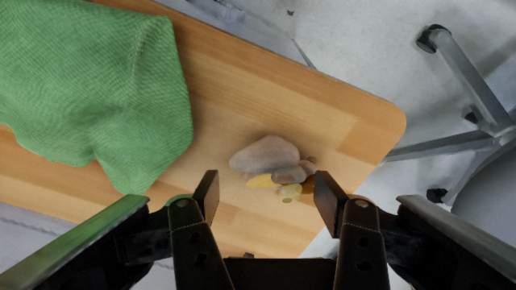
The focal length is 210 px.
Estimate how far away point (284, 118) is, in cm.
15.1
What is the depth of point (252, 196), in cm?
19.2
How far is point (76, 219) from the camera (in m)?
0.231
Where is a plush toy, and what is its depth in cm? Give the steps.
Location: (285, 167)
Opposite edges: (249, 145), (300, 194)
Size in the image = √((300 − 249)² + (194 − 145)²) = 71 px
True size ≈ 4.7 cm
Depth = focal length × true size / size in the image = 210 × 4.7 / 71 = 13.9 cm
